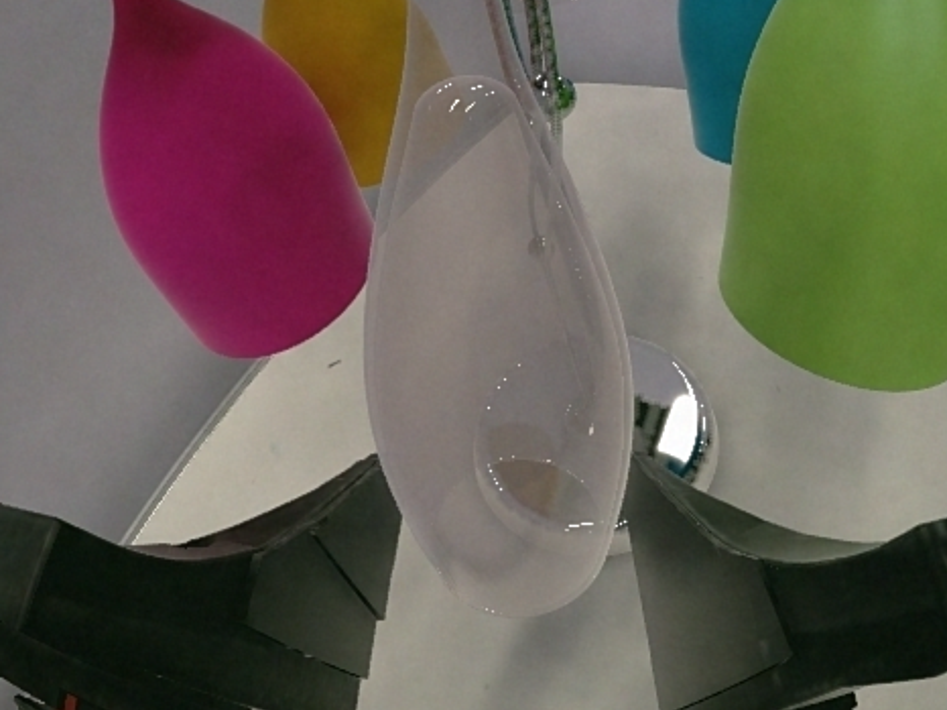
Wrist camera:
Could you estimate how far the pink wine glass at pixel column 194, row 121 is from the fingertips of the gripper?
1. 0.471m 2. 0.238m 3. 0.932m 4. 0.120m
4.
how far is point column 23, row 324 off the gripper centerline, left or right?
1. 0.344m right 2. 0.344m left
2.
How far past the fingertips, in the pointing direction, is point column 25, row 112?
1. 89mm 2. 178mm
2.
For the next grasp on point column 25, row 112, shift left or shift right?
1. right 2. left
2.
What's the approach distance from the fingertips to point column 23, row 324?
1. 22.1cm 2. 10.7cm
2.
